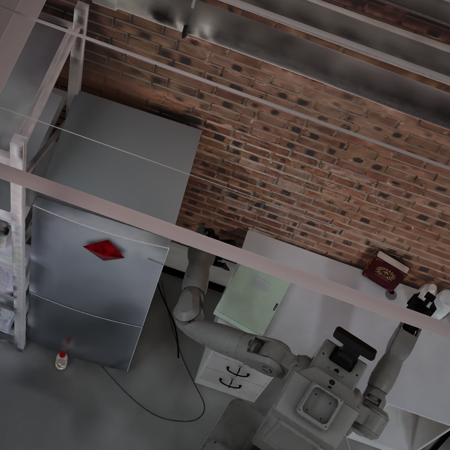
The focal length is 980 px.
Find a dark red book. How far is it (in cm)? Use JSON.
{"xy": [383, 275], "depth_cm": 454.3}
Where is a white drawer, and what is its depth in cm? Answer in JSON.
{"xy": [249, 387], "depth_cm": 486.7}
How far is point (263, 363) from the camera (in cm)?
369.9
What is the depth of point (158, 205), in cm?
373.7
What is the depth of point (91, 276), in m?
3.99
